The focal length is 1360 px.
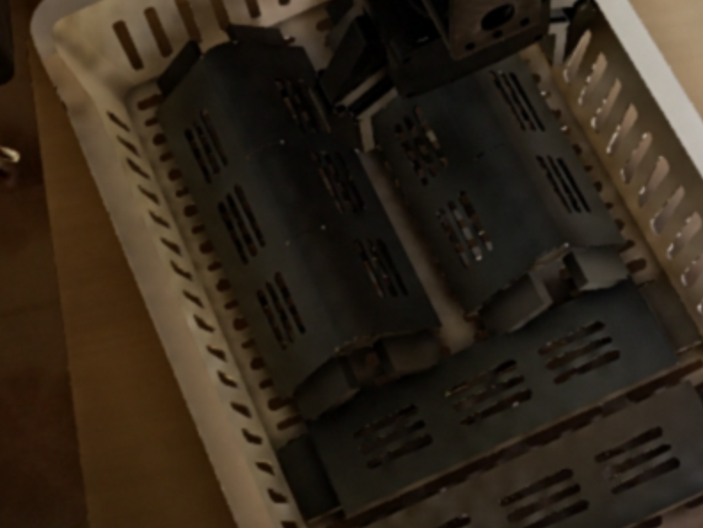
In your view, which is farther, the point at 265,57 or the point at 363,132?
the point at 265,57

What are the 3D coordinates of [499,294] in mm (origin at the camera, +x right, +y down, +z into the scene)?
(76, 16, 703)

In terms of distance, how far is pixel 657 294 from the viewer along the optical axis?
2.329 feet

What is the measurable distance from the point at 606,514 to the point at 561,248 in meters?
0.132

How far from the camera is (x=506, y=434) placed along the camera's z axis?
27.00 inches

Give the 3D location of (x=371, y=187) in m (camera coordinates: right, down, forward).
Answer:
(0.011, -0.041, 0.742)

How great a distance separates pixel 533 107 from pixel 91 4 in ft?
0.797

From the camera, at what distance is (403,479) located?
0.682 m

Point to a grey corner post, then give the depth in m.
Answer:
(487,130), 0.705 m

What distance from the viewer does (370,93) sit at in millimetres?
682

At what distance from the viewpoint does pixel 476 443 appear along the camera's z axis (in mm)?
685

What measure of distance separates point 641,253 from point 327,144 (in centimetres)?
17.7

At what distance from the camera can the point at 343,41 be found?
65.4 centimetres

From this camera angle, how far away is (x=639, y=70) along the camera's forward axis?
2.231ft

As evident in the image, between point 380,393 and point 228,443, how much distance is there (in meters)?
0.087

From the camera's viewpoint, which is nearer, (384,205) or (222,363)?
(222,363)

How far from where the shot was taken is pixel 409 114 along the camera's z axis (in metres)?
0.735
